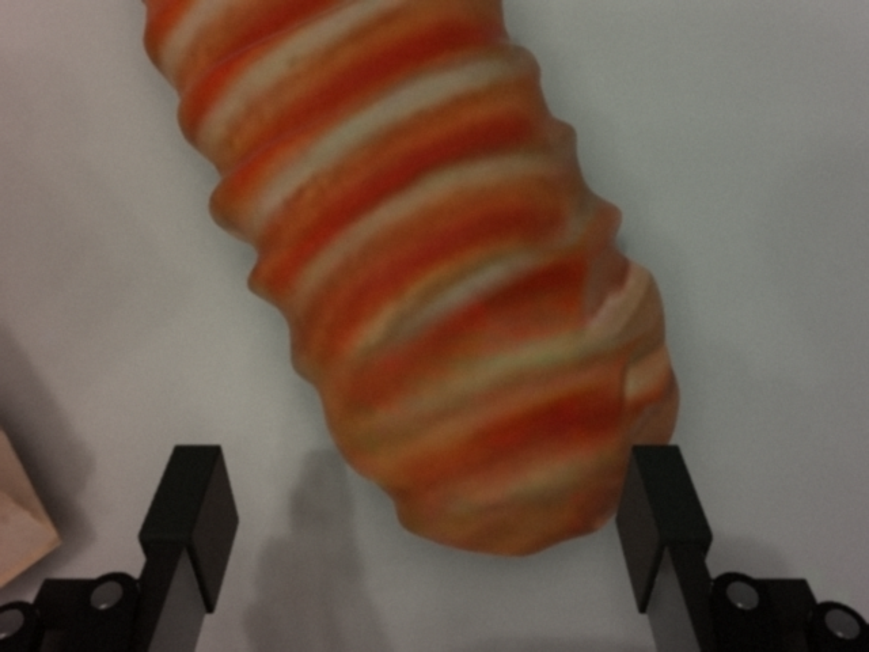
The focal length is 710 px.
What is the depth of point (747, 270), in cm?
15.0
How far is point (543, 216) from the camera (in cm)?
11.9
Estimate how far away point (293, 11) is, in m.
0.12
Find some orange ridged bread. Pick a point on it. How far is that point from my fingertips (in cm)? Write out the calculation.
Where the fingertips would meet: at (427, 484), depth ≈ 10.8 cm
Orange ridged bread: at (524, 409), depth ≈ 11.3 cm
Ahead = object depth - fingertip depth = 11.3 - 10.8 = 0.5 cm
Right of the fingertips ≈ 1.5 cm
Down from the fingertips ≈ -1.1 cm
Distance = sqrt(ahead^2 + right^2 + down^2) = sqrt(0.5^2 + 1.5^2 + (-1.1)^2) = 1.9 cm
